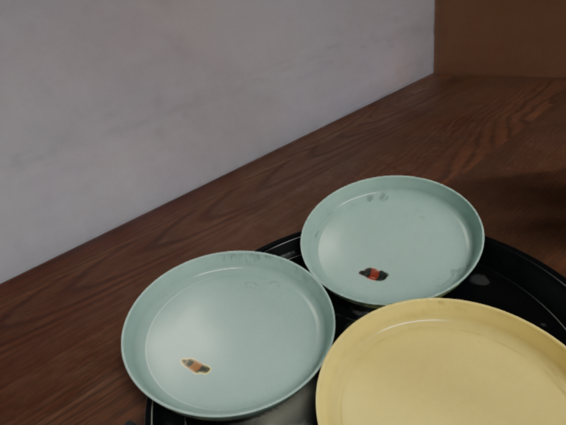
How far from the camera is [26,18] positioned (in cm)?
47.9

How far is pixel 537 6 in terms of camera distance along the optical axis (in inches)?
32.76

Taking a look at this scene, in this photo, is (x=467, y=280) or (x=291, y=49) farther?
(x=291, y=49)

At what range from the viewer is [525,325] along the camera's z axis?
304 mm

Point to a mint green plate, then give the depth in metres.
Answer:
(413,256), 0.405 metres

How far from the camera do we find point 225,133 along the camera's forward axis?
70.5 centimetres

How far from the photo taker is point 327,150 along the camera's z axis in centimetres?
74.0

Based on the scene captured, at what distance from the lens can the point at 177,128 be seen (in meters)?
0.64

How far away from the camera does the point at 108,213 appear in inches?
23.96

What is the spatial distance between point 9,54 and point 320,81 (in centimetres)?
53.7

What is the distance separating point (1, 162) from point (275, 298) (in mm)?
397

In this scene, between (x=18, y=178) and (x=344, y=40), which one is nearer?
(x=18, y=178)

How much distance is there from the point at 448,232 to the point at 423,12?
2.561ft

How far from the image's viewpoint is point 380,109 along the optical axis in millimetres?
890

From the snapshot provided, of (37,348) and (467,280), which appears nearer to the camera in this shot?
(467,280)

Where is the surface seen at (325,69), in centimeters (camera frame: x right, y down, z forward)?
(8.8, -29.6, 81.7)

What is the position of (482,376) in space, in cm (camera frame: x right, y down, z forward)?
(14.7, 12.1, 29.1)

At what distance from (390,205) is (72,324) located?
38.5cm
